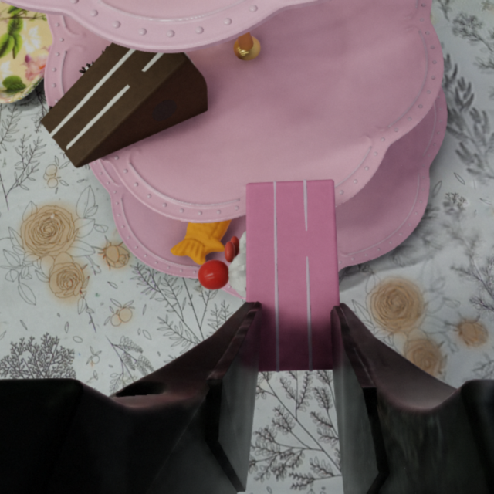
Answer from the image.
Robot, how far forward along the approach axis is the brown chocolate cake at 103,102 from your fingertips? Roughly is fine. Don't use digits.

nine centimetres

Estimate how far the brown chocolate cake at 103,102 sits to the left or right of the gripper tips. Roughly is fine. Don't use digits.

nine centimetres left

